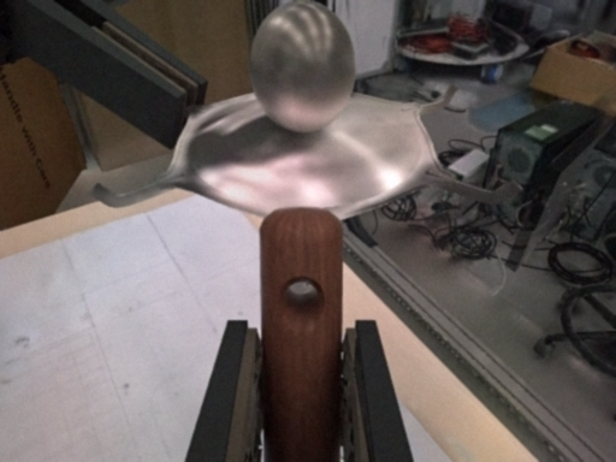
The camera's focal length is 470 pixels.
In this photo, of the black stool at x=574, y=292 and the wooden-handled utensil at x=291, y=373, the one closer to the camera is the wooden-handled utensil.
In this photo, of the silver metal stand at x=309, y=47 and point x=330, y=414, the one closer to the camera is point x=330, y=414.
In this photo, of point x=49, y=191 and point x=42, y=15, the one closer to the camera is point x=42, y=15.
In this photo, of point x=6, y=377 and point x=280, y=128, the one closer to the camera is point x=280, y=128.
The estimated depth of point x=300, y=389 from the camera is 9.0cm.
